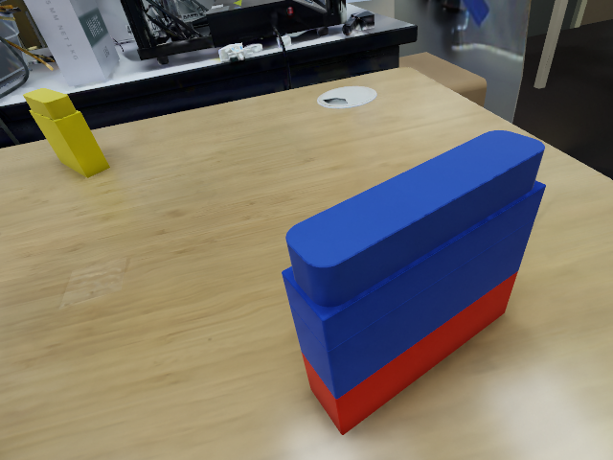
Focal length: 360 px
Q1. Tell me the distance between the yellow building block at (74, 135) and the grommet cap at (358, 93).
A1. 40.1 centimetres

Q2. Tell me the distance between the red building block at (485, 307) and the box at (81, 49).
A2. 80.8 centimetres

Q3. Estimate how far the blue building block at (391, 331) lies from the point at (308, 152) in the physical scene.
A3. 31.5 centimetres

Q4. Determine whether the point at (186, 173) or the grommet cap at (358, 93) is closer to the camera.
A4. the point at (186, 173)

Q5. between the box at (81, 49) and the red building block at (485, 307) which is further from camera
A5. the box

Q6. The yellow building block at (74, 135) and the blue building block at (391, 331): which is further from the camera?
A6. the yellow building block

